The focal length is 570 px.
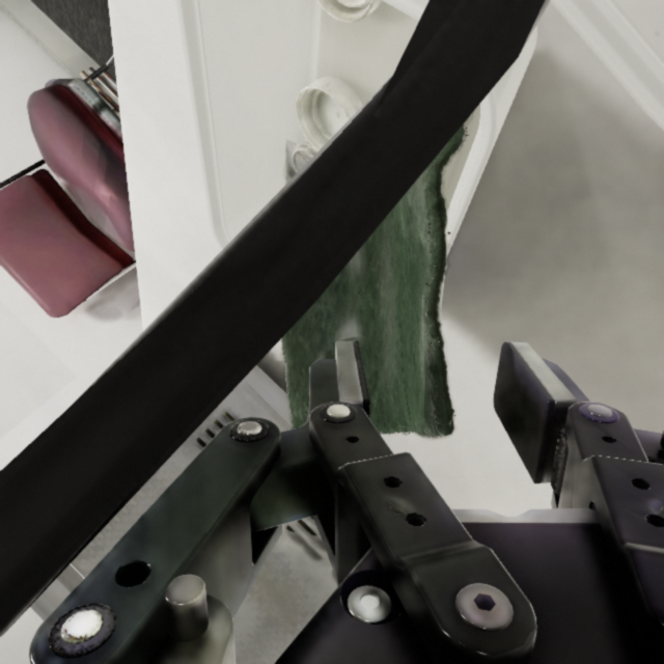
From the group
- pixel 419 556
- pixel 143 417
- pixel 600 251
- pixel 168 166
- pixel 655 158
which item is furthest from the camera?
pixel 168 166

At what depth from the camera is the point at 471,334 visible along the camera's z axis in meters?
0.292

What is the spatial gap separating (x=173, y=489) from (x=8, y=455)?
1.967 metres

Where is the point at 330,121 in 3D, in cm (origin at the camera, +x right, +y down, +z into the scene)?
(-0.1, -9.2, 25.0)

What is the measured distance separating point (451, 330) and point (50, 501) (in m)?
0.293

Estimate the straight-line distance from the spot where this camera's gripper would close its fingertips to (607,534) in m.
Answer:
0.085

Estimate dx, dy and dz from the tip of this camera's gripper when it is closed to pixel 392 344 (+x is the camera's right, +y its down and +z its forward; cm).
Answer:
(-0.4, -0.6, 5.2)

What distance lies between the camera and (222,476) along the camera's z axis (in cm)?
9.9

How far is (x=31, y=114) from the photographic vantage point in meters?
1.759

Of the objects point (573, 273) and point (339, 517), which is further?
point (573, 273)

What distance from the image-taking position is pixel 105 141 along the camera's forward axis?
62.13 inches

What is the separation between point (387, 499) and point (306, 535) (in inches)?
15.60

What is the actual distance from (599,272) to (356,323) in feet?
0.311

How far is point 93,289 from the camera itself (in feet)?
6.050

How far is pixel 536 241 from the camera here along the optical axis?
0.733 ft

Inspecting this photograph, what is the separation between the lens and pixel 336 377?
14.6 centimetres

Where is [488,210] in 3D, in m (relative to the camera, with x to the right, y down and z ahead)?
(0.062, -0.049, 0.229)

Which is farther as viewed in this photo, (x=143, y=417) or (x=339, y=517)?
(x=339, y=517)

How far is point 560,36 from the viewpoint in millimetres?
167

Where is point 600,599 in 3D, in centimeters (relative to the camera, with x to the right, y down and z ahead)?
(3.6, 3.6, 7.7)

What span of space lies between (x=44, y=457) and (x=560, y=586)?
0.262 ft

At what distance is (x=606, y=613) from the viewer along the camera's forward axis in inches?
2.93

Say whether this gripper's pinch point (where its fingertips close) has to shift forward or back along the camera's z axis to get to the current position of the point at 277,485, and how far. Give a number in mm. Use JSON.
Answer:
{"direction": "back", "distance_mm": 55}

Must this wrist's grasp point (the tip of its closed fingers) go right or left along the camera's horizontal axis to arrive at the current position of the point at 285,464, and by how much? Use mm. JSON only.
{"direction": "left", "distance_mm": 36}

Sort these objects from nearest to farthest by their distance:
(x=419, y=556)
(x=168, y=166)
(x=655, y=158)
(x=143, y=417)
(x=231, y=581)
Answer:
(x=143, y=417) → (x=419, y=556) → (x=231, y=581) → (x=655, y=158) → (x=168, y=166)

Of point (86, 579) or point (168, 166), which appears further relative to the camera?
point (168, 166)

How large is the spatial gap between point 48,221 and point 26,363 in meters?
0.470
